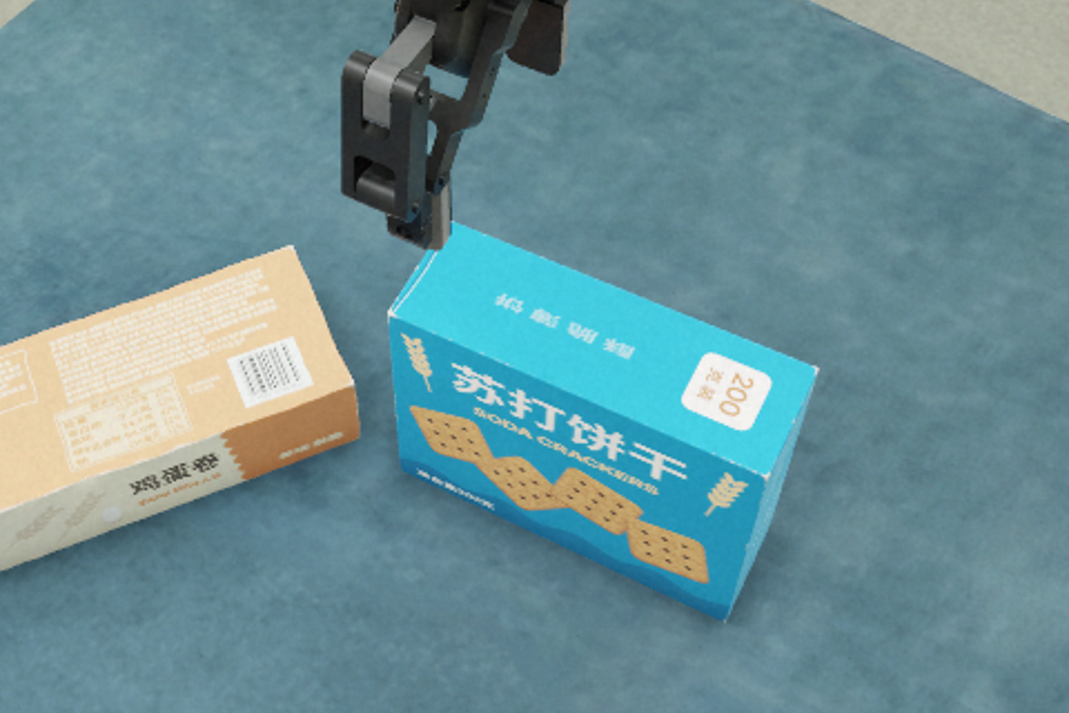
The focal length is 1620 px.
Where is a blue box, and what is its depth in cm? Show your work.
Pixel: (566, 355)
Edge pixels: (390, 341), (778, 498)
Apparent size = √((778 - 390)² + (498 - 341)²) = 419 px
Physical size ≈ 16.8 cm
Depth = focal length × physical size / apparent size = 1620 × 16.8 / 419 = 65.0 cm
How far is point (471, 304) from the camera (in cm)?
66.7
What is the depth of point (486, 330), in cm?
65.8
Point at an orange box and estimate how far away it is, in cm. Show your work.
Pixel: (96, 431)
Edge pixels: (65, 323), (135, 521)
Apparent size = √((135 - 65)² + (521 - 323)²) = 210 px
Physical size ≈ 10.0 cm
Depth = focal length × physical size / apparent size = 1620 × 10.0 / 210 = 77.1 cm
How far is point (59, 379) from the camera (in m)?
0.762
